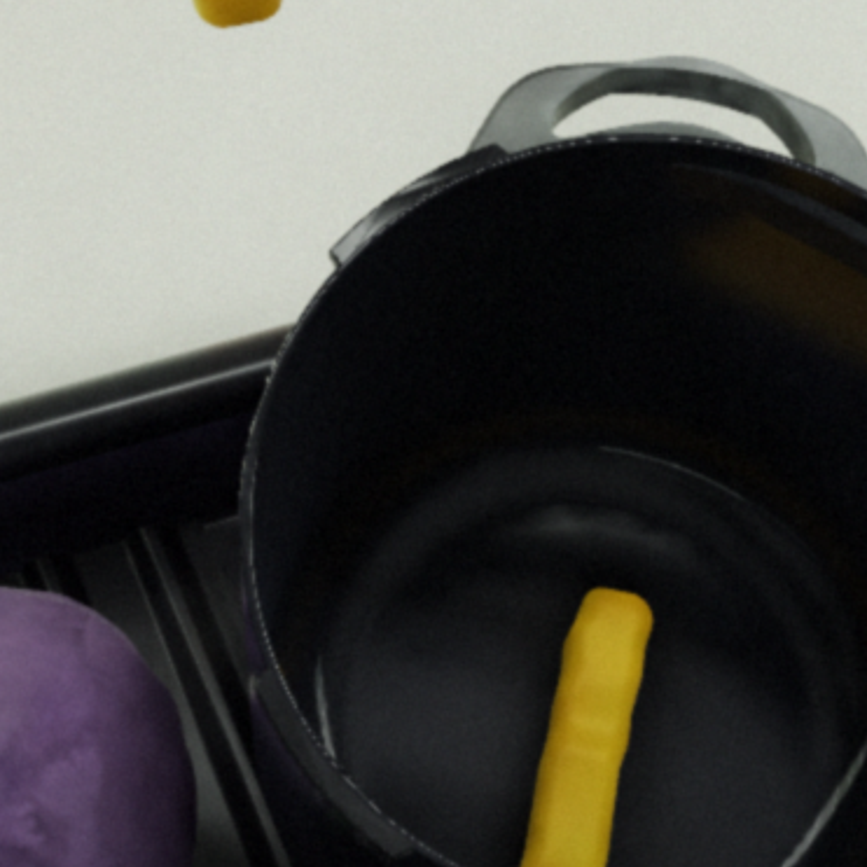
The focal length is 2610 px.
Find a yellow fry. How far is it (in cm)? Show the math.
Location: (564, 770)
Endpoints: (547, 739), (623, 755)
Size in the image = sqrt((623 - 547)^2 + (755 - 739)^2) = 78 px
True size ≈ 1.2 cm
Depth = focal length * true size / size in the image = 2610 * 1.2 / 78 = 40.2 cm
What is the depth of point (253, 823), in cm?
40.4
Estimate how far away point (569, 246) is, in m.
0.387
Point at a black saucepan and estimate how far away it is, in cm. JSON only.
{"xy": [412, 470], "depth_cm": 42.5}
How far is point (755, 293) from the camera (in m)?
0.396
